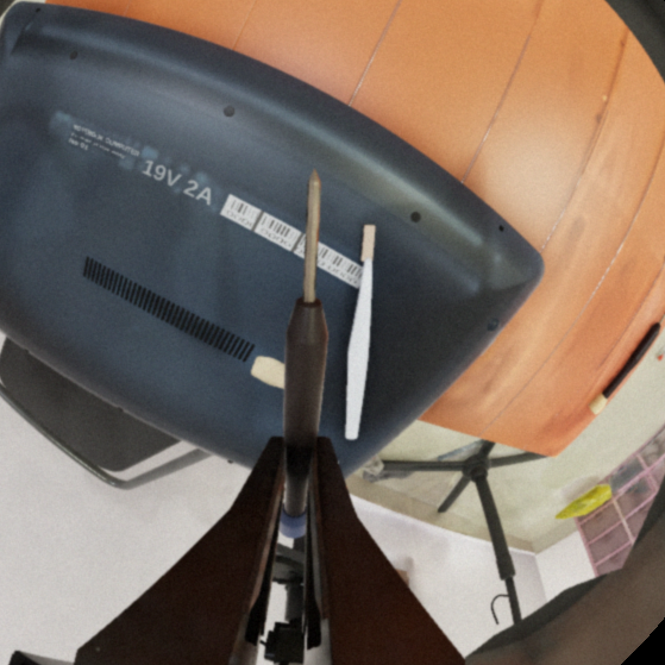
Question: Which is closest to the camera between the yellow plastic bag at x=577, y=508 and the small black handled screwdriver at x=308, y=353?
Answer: small black handled screwdriver

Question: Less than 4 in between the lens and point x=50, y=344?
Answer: no

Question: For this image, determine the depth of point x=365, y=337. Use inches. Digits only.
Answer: 5.8

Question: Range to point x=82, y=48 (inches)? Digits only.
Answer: 2.9

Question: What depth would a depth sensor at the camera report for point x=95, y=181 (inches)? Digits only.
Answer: 4.2

